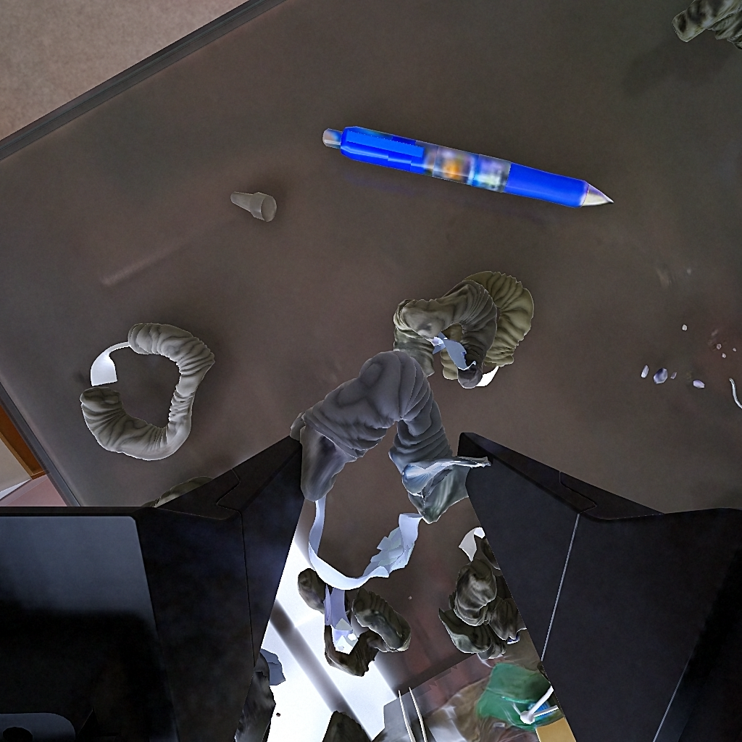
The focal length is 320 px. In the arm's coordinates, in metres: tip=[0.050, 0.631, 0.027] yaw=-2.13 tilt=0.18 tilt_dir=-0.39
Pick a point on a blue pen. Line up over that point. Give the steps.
Blue pen: at (569, 194)
Going straight down, the gripper lands at: (374, 401)
Error right in the picture: about 0.095 m
Error up in the picture: about 0.112 m
Picture right, in the arm's axes = (cos(yaw), sin(yaw)) = (cos(-2.13), sin(-2.13)) = (-0.531, -0.848)
Picture up, in the arm's axes = (-sin(yaw), cos(yaw)) = (0.848, -0.531)
Move = error right * picture right + error up * picture up = 0.095 * (-0.531, -0.848) + 0.112 * (0.848, -0.531) = (0.045, -0.140) m
New position = tip + move = (0.050, 0.631) + (0.045, -0.140) = (0.095, 0.491) m
Distance to move = sqrt(0.045^2 + (-0.140)^2) = 0.147 m
Lined up to begin with (within 0.02 m)? 0.147 >= 0.02, so no
